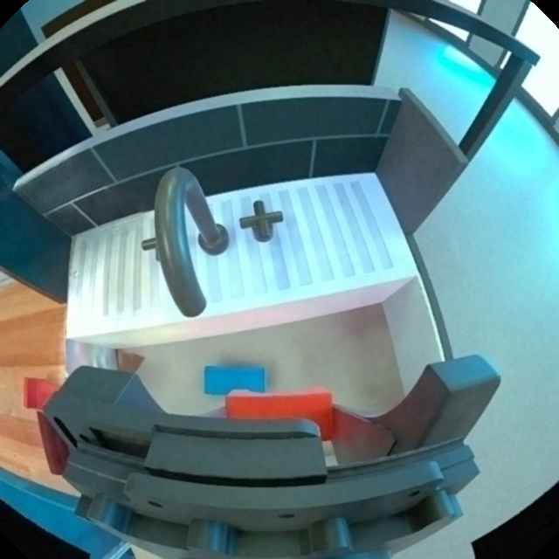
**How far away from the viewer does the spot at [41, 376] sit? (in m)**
0.174 m

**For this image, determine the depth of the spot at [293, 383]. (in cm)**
26.3 cm

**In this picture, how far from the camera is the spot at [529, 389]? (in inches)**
23.9 in

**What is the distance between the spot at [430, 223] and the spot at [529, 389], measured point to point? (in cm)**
80.7 cm

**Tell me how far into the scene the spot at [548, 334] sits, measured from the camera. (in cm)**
67.4 cm

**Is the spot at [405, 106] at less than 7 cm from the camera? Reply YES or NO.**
NO

